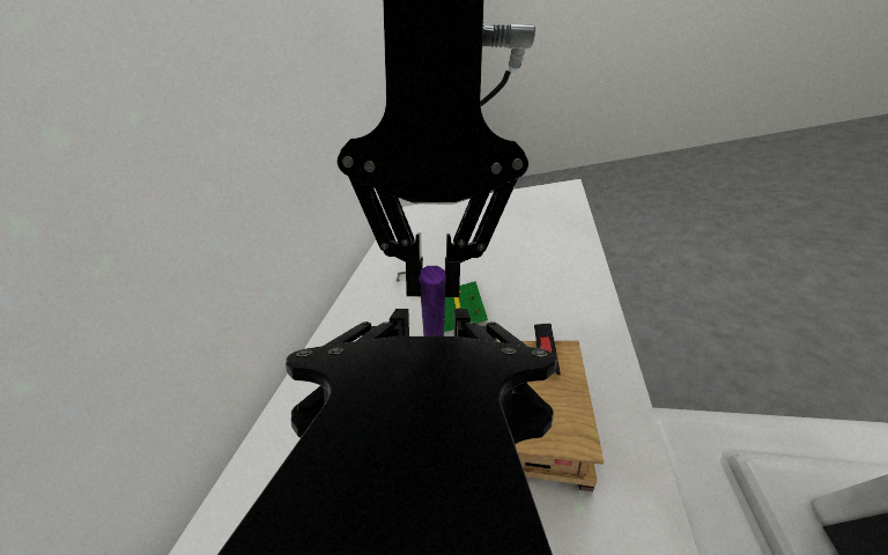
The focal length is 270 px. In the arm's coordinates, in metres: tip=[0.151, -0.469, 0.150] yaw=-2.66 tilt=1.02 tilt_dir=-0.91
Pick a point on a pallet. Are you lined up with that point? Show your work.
Pallet: at (589, 482)
Where the gripper would land, going straight down: (470, 403)
Gap right in the picture ≈ 0.082 m
Gap up in the picture ≈ -0.048 m
Picture right, in the arm's axes = (cos(yaw), sin(yaw)) = (cos(-2.66), sin(-2.66)) = (-0.886, -0.463)
Picture up, in the arm's axes = (-sin(yaw), cos(yaw)) = (0.463, -0.886)
Move = gap right * picture right + gap up * picture up = 0.082 * (-0.886, -0.463) + (-0.048) * (0.463, -0.886) = (-0.095, 0.005) m
New position = tip + move = (0.151, -0.469) + (-0.095, 0.005) = (0.056, -0.464) m
Distance to move = sqrt((-0.095)^2 + 0.005^2) = 0.095 m
Lined up (within 0.02 m)? 0.095 >= 0.02, so no
